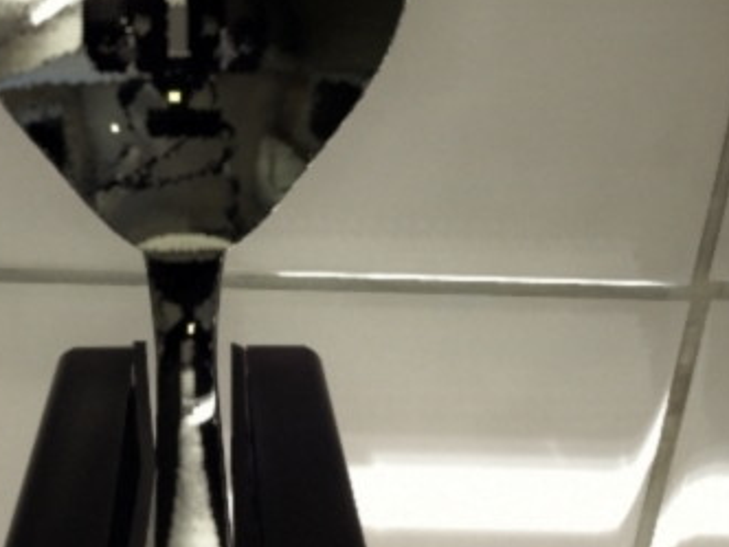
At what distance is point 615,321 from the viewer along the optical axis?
14.1 centimetres

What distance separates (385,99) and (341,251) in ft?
0.071

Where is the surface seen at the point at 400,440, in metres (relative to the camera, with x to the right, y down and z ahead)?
(0.005, 0.024, 0.145)

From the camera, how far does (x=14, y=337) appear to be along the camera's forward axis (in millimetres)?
130

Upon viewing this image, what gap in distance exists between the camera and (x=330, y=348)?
0.449ft

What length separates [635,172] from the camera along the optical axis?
13.1 centimetres

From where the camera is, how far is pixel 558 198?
0.131 metres

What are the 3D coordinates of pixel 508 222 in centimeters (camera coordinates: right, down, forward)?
(1.9, -0.7, 13.2)

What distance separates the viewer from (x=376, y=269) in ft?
0.434

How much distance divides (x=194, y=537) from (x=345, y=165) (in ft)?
0.196

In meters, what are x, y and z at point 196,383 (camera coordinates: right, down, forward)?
(-0.012, 0.008, 0.070)

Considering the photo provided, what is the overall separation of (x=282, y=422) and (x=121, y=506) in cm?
1.3

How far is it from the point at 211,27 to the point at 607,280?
0.085 metres

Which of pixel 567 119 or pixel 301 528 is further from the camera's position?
pixel 567 119

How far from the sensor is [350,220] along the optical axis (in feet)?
0.422

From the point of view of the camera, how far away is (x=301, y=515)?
6.1cm

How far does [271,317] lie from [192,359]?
0.211 ft

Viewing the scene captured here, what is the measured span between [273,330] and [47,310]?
0.104 ft

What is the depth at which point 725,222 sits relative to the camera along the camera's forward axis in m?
0.136
